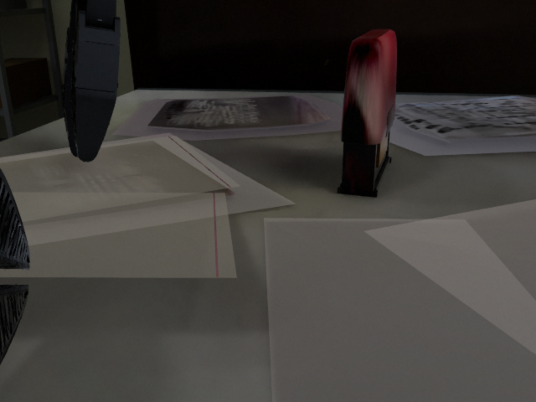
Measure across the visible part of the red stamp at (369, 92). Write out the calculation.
Actual size ≈ 10.0 cm
Endpoints: (362, 195), (374, 29)
Apparent size = sqrt((374 - 362)^2 + (195 - 29)^2) = 166 px
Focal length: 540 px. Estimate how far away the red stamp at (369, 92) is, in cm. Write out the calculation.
Distance = focal length * actual size / apparent size = 540 * 10.0 / 166 = 32.5 cm
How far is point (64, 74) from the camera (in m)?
0.422
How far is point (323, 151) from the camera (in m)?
0.428
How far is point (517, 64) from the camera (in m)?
0.633
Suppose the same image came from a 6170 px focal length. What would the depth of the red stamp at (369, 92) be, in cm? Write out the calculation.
Distance = focal length * actual size / apparent size = 6170 * 10.0 / 166 = 371.7 cm
